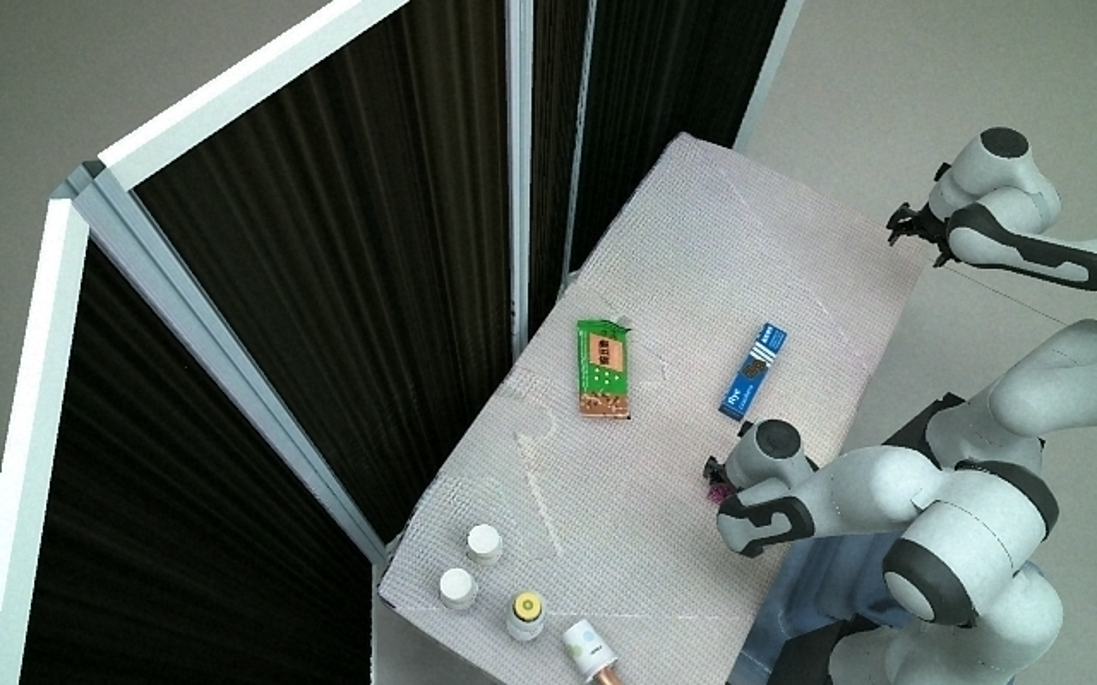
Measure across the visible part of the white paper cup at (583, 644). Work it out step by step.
True span: about 8.6 cm
Endpoints: (571, 626), (600, 669)
Apparent span = sqrt((600 - 571)^2 + (669 - 626)^2) = 52 px
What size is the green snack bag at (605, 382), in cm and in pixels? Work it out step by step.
True span: about 20.7 cm
Endpoints: (605, 320), (605, 417)
Apparent span = 417 - 320 = 97 px
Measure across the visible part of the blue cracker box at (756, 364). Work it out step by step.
True span: about 21.4 cm
Endpoints: (728, 417), (776, 327)
Apparent span = sqrt((776 - 728)^2 + (417 - 327)^2) = 102 px
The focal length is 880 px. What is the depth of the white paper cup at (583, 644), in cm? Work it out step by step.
Distance = focal length * true span / apparent span = 880 * 8.6 / 52 = 145.5 cm
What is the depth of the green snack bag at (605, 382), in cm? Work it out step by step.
Distance = focal length * true span / apparent span = 880 * 20.7 / 97 = 187.8 cm
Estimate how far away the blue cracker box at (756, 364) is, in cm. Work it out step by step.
Distance = focal length * true span / apparent span = 880 * 21.4 / 102 = 184.6 cm
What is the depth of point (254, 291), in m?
1.017
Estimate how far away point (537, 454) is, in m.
1.702
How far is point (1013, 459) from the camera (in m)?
1.617
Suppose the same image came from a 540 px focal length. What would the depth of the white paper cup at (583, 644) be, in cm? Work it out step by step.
Distance = focal length * true span / apparent span = 540 * 8.6 / 52 = 89.3 cm
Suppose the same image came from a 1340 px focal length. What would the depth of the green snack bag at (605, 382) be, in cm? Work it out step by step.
Distance = focal length * true span / apparent span = 1340 * 20.7 / 97 = 286.0 cm
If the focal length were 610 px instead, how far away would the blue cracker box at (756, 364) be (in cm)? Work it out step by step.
Distance = focal length * true span / apparent span = 610 * 21.4 / 102 = 128.0 cm
